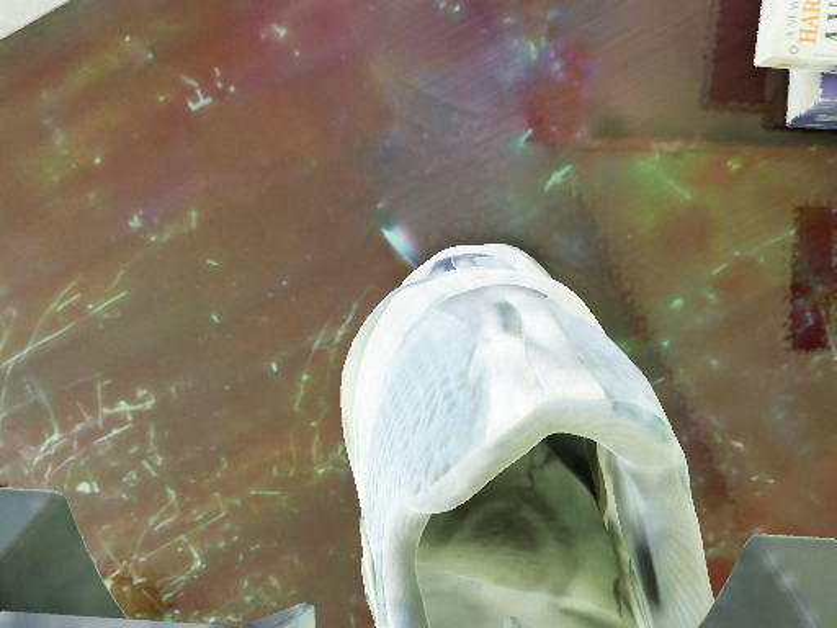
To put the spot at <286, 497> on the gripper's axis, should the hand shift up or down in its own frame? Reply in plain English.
For pointing at the spot at <286, 497>, the required vertical shift in gripper coordinates is down.
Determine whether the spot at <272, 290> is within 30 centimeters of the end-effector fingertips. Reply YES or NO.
YES
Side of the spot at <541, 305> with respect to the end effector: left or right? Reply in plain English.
From the hand's current position, the spot at <541, 305> is to the right.
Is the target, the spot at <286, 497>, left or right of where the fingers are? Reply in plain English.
Aligning the TCP with the spot at <286, 497> requires a shift to the left.
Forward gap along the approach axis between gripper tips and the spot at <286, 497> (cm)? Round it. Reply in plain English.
Projected onto the approach axis, the distance from the fingertips to the spot at <286, 497> comes to 17 centimeters.
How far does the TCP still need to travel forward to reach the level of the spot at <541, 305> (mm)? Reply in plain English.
In the pointing direction, the distance still to close between the jaws and the spot at <541, 305> is 35 millimeters.
